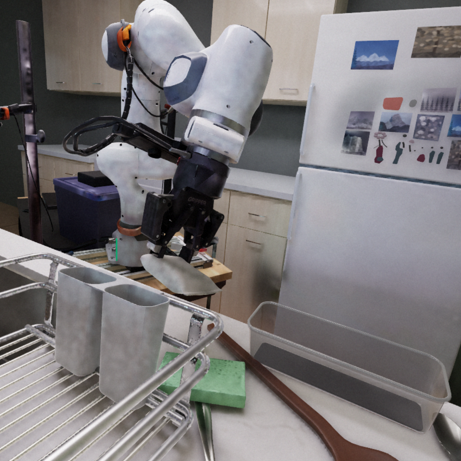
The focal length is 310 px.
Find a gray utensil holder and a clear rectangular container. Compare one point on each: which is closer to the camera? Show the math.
Gray utensil holder: at (118, 309), depth ~ 32.4 cm
Clear rectangular container: at (321, 351), depth ~ 44.6 cm
Comparison: 32.4 < 44.6
Answer: gray utensil holder
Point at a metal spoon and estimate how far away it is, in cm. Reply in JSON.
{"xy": [201, 411], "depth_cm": 35.0}
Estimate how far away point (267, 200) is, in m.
1.72
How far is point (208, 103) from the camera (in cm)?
41.2
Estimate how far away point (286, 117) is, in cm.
218.5
